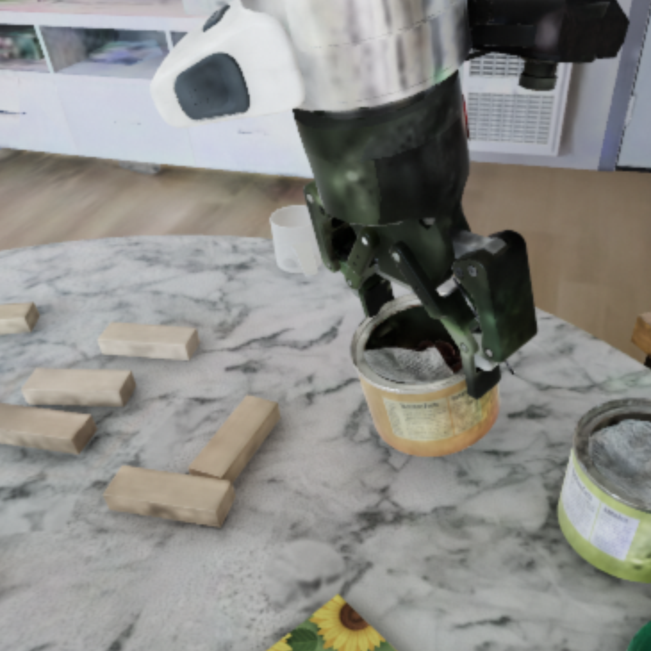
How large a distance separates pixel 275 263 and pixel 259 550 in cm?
33.6

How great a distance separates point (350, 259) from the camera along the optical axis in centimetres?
36.6

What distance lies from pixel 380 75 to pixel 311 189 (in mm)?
124

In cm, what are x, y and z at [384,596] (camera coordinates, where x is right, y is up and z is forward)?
(3.2, -14.9, 33.8)

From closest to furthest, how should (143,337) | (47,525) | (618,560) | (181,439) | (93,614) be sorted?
(618,560), (93,614), (47,525), (181,439), (143,337)

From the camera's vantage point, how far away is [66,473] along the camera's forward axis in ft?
1.431

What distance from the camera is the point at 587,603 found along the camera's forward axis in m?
0.322

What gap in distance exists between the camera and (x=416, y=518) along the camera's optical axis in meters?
0.380

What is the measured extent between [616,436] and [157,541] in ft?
0.896

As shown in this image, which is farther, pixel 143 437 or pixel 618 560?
pixel 143 437

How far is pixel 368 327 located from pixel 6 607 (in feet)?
0.849

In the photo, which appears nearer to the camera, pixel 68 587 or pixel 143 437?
pixel 68 587

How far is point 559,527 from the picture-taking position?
0.365m

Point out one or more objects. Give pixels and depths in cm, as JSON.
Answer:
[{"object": "green label metal can", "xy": [623, 516], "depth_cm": 30.7}, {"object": "wooden block", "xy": [127, 496], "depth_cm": 39.4}]

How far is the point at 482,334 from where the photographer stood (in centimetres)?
30.3

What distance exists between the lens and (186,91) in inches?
10.72

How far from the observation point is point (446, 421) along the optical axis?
0.363 m

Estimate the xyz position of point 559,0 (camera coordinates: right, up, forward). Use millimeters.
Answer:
(96, 131, 273)
